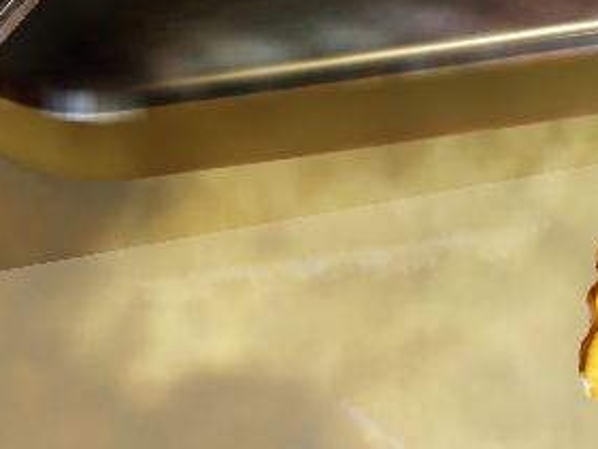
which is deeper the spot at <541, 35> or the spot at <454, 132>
the spot at <454, 132>

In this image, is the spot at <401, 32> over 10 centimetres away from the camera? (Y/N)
Y

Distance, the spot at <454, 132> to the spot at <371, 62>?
about 4.2 centimetres

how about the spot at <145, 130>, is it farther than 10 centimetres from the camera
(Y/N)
Y

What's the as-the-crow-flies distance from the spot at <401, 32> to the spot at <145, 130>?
about 4.5 centimetres

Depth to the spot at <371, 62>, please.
about 20.1 centimetres

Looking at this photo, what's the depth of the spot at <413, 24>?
about 20.2 centimetres

